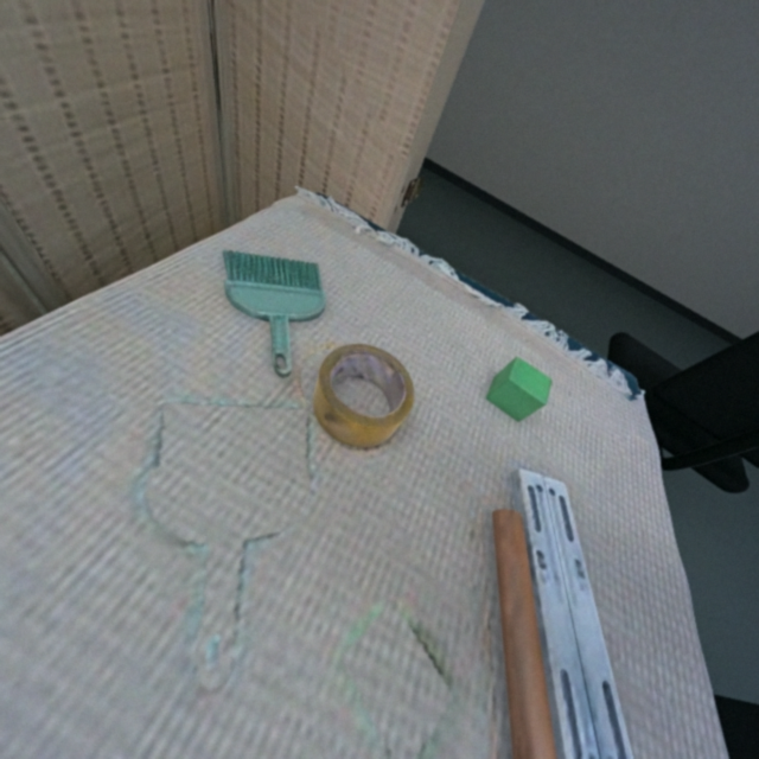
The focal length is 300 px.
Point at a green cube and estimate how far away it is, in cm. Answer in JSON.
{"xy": [511, 390], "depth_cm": 37.0}
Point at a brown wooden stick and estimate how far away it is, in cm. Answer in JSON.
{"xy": [514, 623], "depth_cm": 23.7}
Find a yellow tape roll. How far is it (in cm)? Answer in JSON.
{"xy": [342, 361], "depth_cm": 31.0}
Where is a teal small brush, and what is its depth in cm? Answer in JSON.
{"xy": [305, 305], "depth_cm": 37.6}
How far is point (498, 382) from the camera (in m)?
0.39
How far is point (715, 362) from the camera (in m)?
0.72
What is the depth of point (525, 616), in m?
0.24
